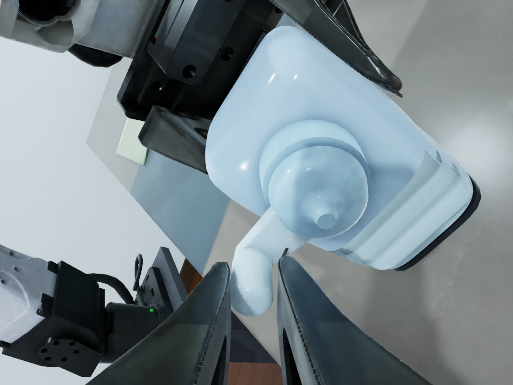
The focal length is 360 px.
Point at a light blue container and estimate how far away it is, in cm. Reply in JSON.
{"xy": [295, 147], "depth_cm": 9.0}
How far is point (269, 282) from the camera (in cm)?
8.9
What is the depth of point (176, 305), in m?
0.421
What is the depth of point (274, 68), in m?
0.100
